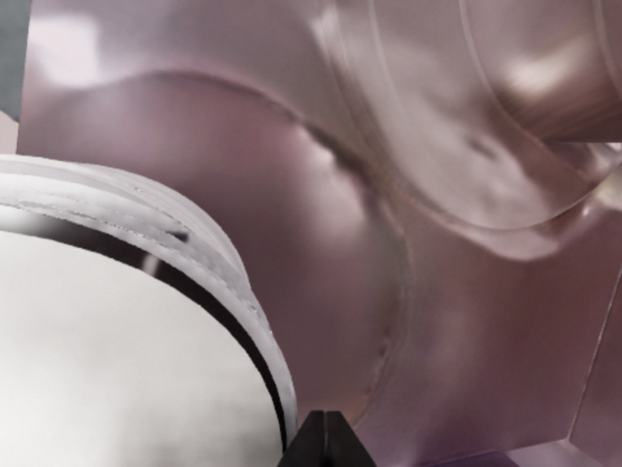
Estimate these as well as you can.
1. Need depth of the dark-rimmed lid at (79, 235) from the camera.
Approx. 7.1 cm
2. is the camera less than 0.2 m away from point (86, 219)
Yep
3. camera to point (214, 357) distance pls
Approx. 8.5 cm
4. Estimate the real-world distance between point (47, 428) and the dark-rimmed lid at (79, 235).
Approx. 3.8 cm
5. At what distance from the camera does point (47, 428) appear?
Approx. 7.3 cm
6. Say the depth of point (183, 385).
Approx. 8.3 cm
